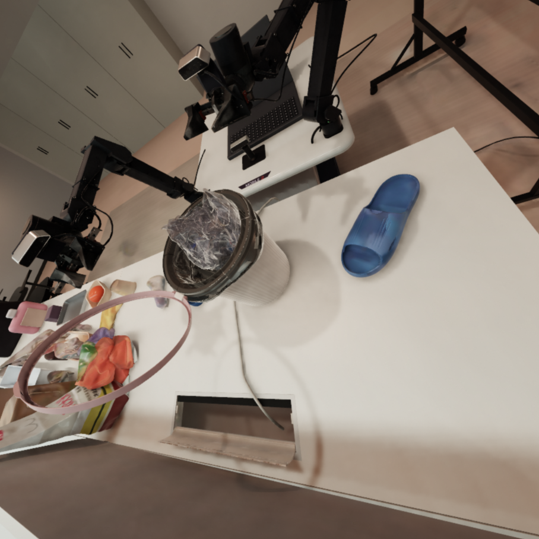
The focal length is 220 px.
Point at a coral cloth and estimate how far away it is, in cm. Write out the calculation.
Pixel: (111, 358)
Opposite edges: (95, 357), (128, 374)
Apparent size = sqrt((128 - 95)^2 + (374 - 357)^2) = 37 px
True size: about 13.0 cm
Distance from the camera = focal length * true size / apparent size = 220 * 13.0 / 37 = 77.3 cm
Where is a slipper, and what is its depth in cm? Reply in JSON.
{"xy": [386, 228], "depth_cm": 46.2}
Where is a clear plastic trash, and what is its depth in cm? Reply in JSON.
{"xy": [211, 240], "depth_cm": 41.9}
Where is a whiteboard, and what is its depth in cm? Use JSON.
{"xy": [460, 56], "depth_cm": 102.5}
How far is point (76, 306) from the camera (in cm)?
131.2
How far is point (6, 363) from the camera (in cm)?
143.3
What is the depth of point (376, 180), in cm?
59.3
